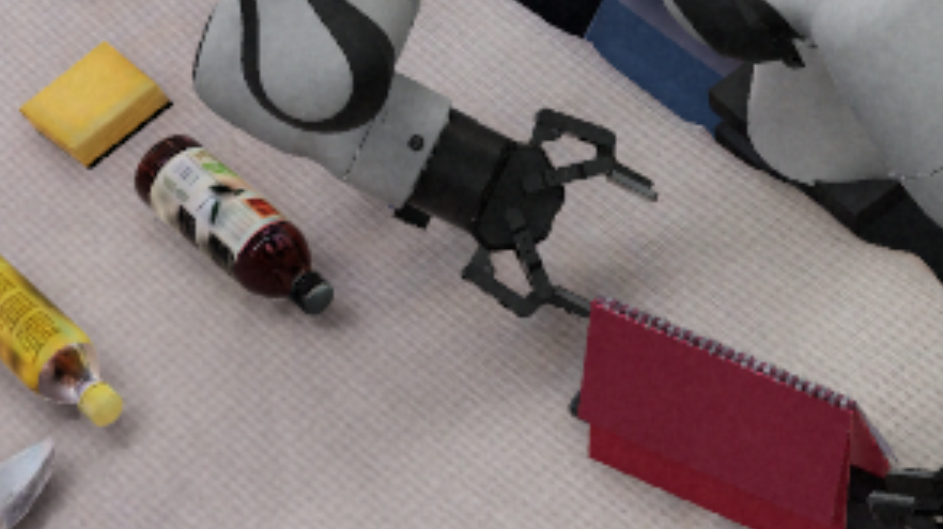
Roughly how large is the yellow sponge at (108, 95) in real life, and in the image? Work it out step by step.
Real size ≈ 9.1 cm
Edge pixels: (51, 141), (141, 70)
Size in pixels = √((141 − 51)² + (141 − 70)²) = 115 px
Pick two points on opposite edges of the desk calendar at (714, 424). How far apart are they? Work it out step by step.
Real size ≈ 20.7 cm
Edge pixels: (584, 367), (846, 483)
Size in pixels = √((846 − 584)² + (483 − 367)²) = 287 px
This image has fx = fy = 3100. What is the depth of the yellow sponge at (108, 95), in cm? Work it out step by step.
Depth = focal length × real size ÷ size in pixels = 3100 × 9.1 ÷ 115 = 245.3 cm
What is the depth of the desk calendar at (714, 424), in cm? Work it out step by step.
Depth = focal length × real size ÷ size in pixels = 3100 × 20.7 ÷ 287 = 223.6 cm
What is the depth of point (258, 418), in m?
2.292
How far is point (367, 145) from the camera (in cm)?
217.6
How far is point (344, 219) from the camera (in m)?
2.379
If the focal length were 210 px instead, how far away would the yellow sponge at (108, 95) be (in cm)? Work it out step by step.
Depth = focal length × real size ÷ size in pixels = 210 × 9.1 ÷ 115 = 16.6 cm
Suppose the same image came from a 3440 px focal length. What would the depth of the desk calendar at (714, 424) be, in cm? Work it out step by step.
Depth = focal length × real size ÷ size in pixels = 3440 × 20.7 ÷ 287 = 248.1 cm
